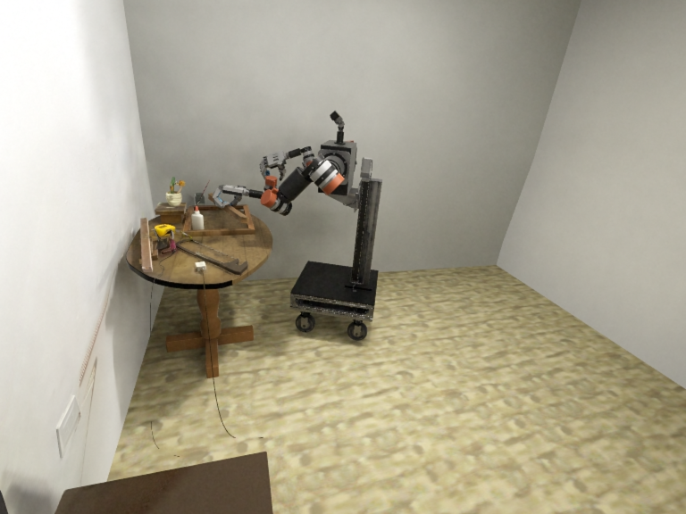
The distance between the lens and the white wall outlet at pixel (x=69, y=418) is 118 cm.
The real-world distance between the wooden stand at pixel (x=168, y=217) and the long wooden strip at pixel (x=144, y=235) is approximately 38 cm.
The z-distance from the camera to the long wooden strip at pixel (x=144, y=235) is 181 cm.
